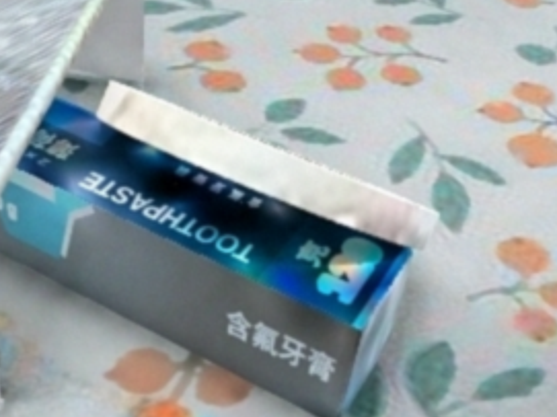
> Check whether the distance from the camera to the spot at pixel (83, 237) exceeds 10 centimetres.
Yes.
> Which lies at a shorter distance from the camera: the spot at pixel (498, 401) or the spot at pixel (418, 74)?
The spot at pixel (498, 401).
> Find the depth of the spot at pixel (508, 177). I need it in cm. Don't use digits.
Forty-five centimetres.
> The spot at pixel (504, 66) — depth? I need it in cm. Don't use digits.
Fifty-three centimetres.
